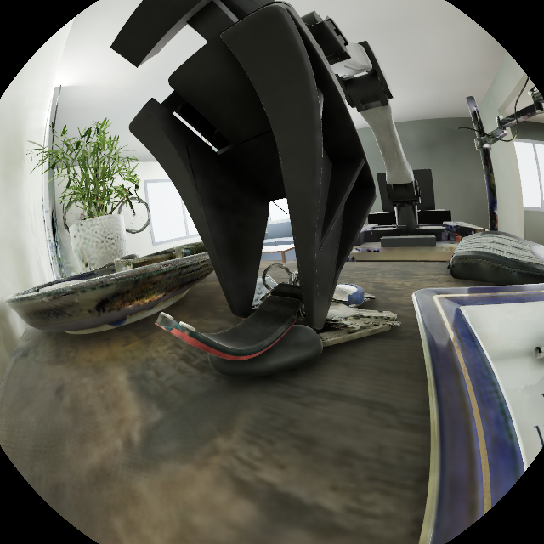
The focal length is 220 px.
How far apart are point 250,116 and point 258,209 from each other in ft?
0.197

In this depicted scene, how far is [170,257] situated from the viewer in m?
0.242

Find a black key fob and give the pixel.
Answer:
(304, 348)

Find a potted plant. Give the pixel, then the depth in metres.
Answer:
(87, 242), 0.409 metres

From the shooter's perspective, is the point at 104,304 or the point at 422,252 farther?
the point at 422,252

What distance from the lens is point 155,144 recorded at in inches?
3.33

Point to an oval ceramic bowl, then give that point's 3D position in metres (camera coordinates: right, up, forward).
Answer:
[164,284], at (-0.077, -0.009, 0.146)

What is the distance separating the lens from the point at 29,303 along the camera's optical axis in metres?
0.082

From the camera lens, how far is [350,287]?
0.479 feet

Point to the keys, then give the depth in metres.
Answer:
(265, 323), 0.098 metres

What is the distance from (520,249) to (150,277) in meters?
0.301

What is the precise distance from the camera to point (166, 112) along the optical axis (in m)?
0.077

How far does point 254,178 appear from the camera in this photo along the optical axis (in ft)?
0.414

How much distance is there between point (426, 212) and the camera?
0.936 m

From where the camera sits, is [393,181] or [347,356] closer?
[347,356]

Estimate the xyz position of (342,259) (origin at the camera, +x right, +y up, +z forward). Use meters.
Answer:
(0.033, 0.006, 0.100)

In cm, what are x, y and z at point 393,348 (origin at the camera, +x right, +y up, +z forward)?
(5.5, -3.5, 8.6)

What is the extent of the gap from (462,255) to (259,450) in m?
0.192

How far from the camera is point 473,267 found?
124 millimetres

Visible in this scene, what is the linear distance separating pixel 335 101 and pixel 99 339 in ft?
0.684

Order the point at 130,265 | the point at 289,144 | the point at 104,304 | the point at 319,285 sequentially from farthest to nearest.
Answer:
the point at 130,265, the point at 104,304, the point at 319,285, the point at 289,144
